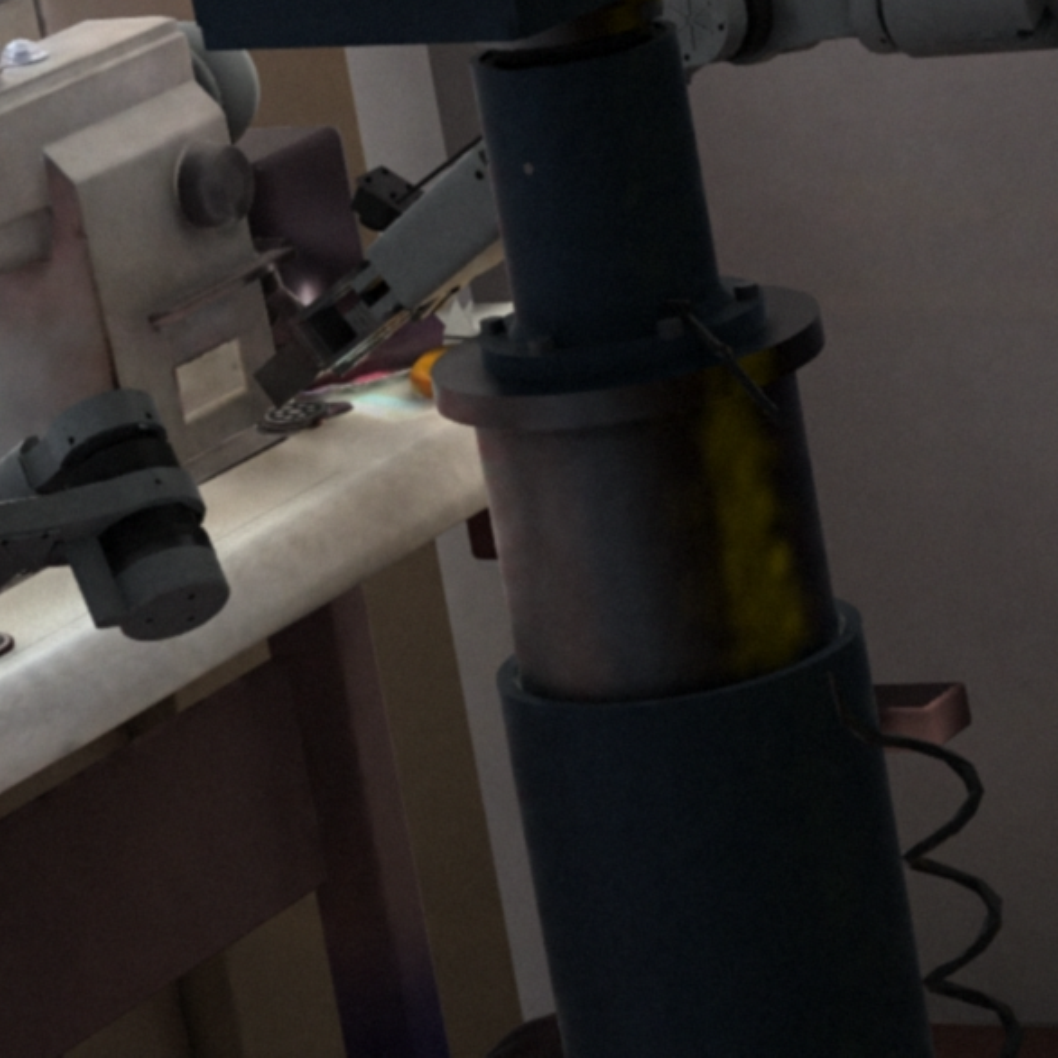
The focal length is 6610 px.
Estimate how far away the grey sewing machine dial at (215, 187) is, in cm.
345.9
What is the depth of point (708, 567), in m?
2.668
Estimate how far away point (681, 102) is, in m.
2.669
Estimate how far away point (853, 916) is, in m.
2.714
